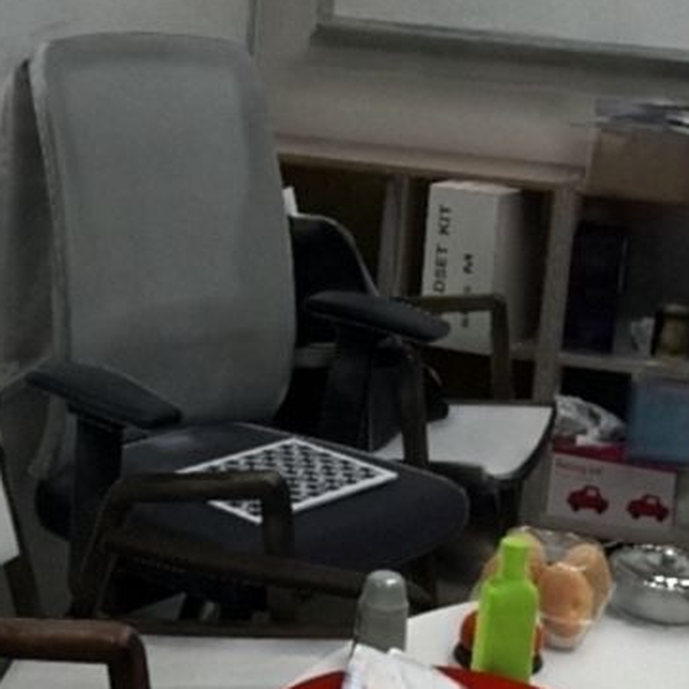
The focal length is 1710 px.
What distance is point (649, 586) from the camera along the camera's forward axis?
4.685ft

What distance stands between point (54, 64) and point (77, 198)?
7.31 inches

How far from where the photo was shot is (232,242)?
2.61 m

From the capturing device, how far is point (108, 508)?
6.962 feet

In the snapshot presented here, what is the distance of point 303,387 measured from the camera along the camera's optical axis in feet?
9.69

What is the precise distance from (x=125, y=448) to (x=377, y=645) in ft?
4.20

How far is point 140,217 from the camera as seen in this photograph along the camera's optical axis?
2.49 metres

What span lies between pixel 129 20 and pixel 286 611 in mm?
1157

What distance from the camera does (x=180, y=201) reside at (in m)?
2.55

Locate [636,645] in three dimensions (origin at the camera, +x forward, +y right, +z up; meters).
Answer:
(1.398, 0.239, -0.247)

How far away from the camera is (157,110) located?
2.53 metres

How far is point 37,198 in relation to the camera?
2.50 metres

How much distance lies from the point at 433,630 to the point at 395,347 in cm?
134.2

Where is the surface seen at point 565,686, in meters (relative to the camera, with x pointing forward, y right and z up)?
(1.310, 0.170, -0.263)
